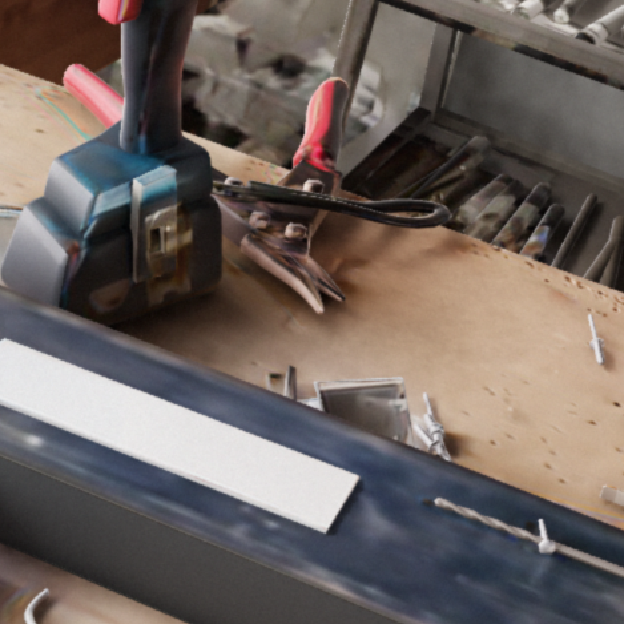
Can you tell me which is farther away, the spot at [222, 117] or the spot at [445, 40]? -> The spot at [222, 117]
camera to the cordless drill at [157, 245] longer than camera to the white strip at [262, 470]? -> Yes
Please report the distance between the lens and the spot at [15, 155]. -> Roughly 94.2cm
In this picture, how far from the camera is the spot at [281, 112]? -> Roughly 239.7cm
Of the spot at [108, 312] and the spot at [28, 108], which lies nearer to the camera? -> The spot at [108, 312]
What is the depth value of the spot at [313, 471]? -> Roughly 67.7cm
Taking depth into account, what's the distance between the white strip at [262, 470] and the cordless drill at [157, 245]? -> Roughly 18.6cm
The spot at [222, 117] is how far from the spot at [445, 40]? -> Roughly 45.4cm
